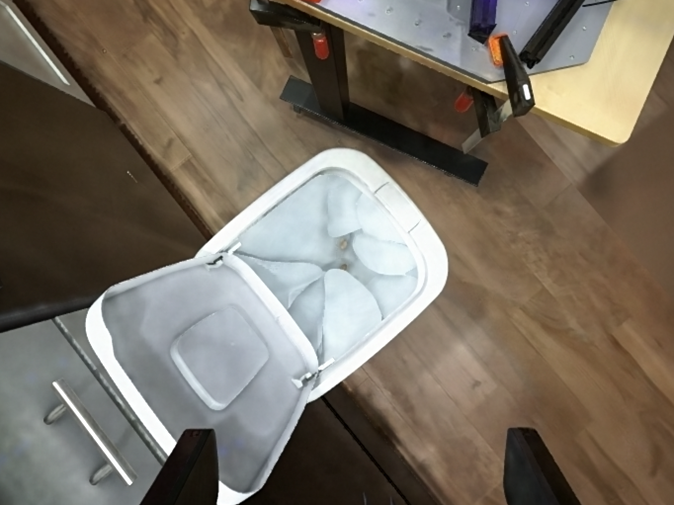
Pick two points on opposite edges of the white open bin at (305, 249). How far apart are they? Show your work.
Physical span ~ 44.7 cm
Edges: (141, 420), (420, 211)
Span in pixels = sqrt((420 - 141)**2 + (420 - 211)**2) = 349 px
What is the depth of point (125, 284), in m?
0.41
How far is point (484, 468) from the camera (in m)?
1.12
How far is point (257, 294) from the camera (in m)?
0.65
